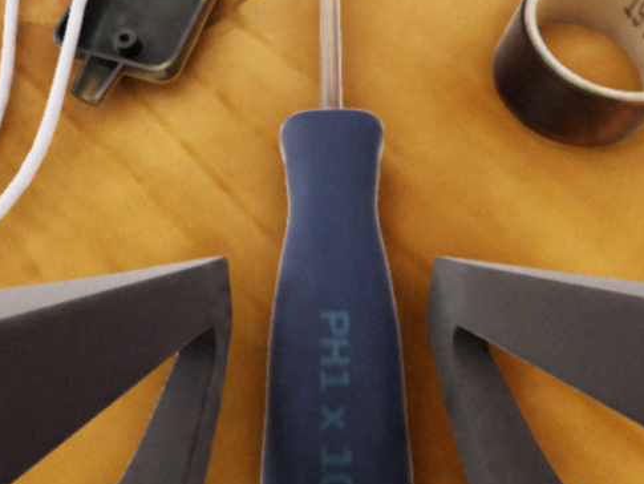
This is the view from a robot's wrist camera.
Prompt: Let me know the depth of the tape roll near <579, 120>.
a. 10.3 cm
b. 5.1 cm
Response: a. 10.3 cm

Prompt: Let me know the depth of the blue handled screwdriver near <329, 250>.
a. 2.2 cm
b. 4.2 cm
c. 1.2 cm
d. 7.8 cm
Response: d. 7.8 cm

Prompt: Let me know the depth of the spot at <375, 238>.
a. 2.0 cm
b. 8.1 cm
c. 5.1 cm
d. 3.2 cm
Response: b. 8.1 cm

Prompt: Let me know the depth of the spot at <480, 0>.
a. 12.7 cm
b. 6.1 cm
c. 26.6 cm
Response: a. 12.7 cm

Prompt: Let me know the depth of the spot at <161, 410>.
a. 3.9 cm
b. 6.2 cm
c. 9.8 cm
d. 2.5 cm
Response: b. 6.2 cm

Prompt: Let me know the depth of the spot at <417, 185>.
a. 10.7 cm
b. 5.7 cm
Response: a. 10.7 cm

